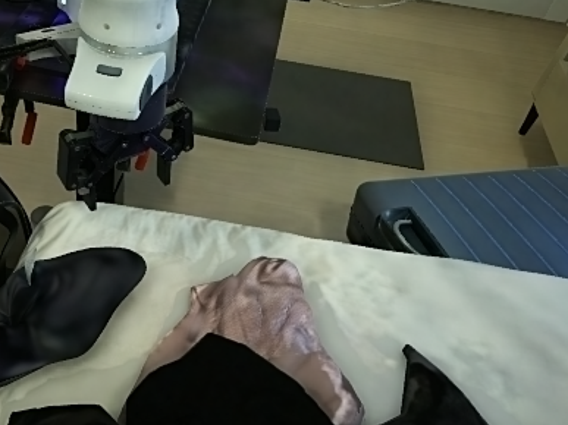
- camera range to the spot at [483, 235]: 1.417m
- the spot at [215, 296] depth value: 0.790m
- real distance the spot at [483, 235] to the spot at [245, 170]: 0.807m
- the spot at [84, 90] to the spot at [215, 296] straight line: 0.375m
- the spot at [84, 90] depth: 0.487m
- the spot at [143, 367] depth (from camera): 0.721m
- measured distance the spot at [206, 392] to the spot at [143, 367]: 0.134m
